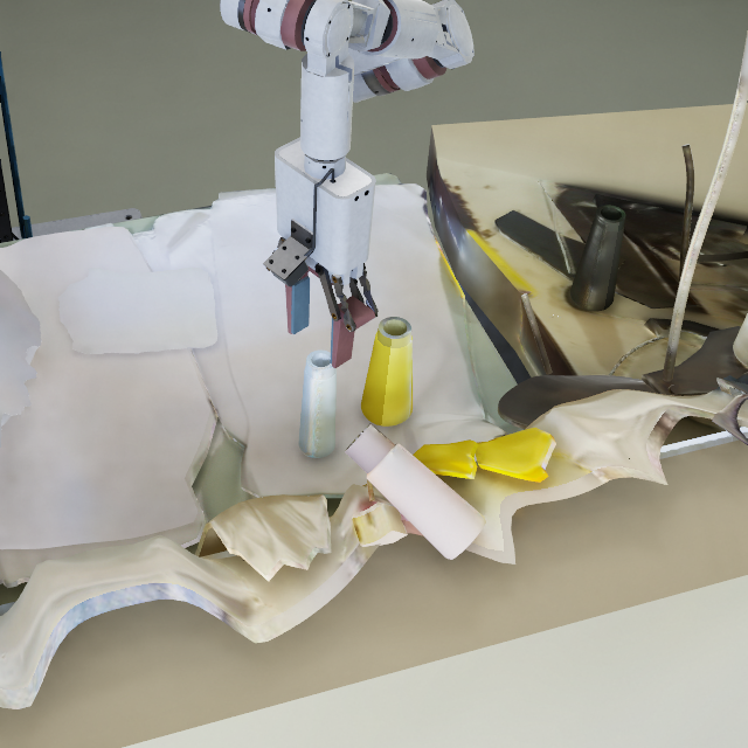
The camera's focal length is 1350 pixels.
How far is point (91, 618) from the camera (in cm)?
104.9
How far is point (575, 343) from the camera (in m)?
1.448
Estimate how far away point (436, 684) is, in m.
1.067
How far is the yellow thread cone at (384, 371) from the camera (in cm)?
131.9
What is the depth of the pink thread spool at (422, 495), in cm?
107.1
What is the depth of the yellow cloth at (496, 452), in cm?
112.5
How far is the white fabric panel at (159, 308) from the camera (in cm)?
142.8
